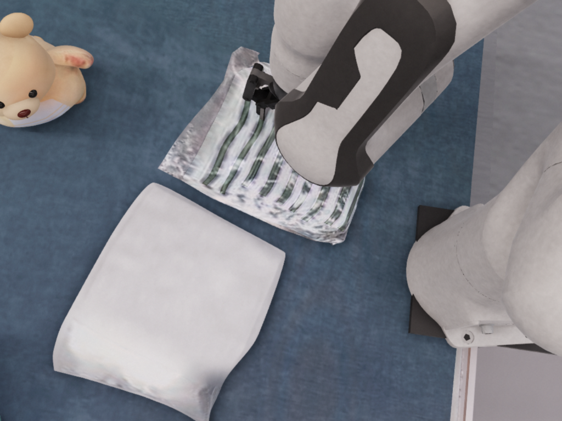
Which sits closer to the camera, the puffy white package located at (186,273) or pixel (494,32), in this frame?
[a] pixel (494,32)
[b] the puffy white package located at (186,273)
[b]
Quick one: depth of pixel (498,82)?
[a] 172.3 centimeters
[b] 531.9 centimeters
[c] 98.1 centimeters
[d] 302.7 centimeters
[a]
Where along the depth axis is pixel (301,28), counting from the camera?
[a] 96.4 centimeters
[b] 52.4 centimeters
[b]
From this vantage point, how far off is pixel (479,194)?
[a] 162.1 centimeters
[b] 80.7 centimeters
[a]
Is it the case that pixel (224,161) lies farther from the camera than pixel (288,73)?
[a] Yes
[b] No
[a]
